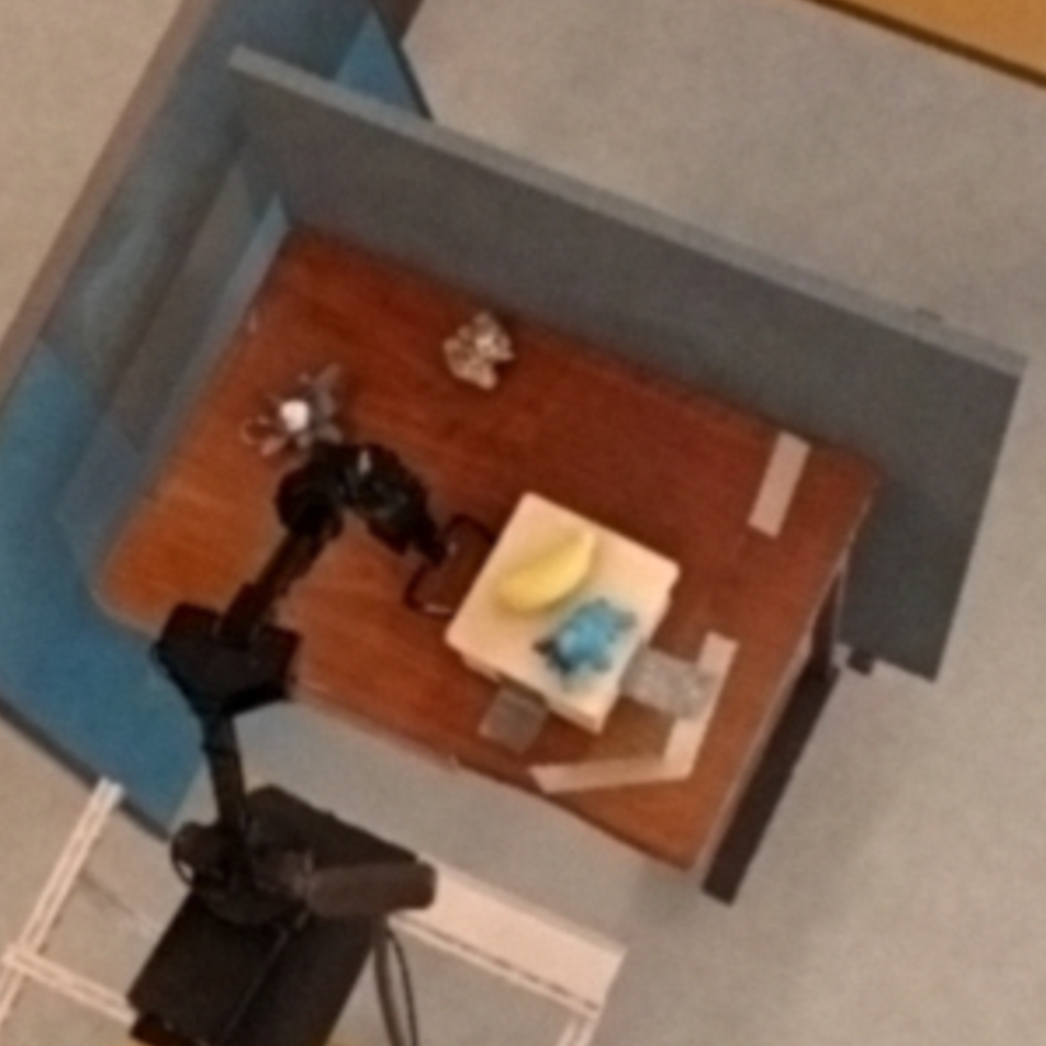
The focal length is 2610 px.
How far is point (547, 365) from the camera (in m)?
2.388
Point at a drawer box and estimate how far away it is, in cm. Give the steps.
Pixel: (627, 578)
Endpoints: (483, 566), (636, 650)
Size in the image = √((636 − 483)² + (650 − 566)²) = 175 px
Real size ≈ 15.1 cm
Distance from the camera = focal length × real size / size in the image = 2610 × 15.1 / 175 = 225.2 cm
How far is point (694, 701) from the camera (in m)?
2.303
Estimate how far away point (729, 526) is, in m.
2.334
